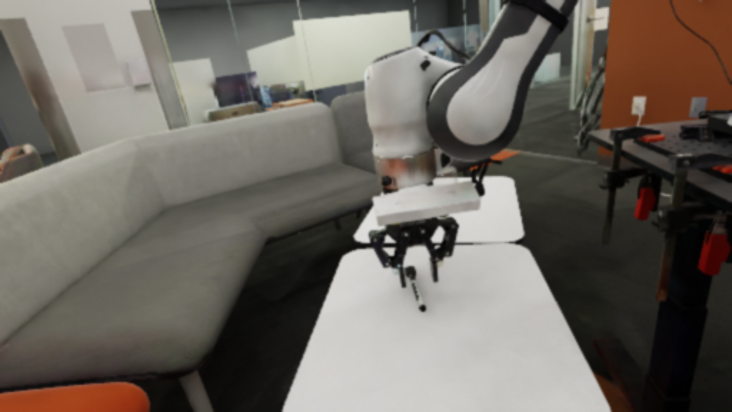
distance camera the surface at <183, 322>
About 94.9 centimetres from the camera.
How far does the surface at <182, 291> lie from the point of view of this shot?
Around 108.8 centimetres.
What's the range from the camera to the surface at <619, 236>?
Looks like 188.7 centimetres.
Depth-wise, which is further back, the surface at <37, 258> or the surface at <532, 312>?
the surface at <37, 258>
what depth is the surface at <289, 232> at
Somewhere near 156.5 centimetres.
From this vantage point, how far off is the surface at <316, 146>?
I'd estimate 211.4 centimetres.
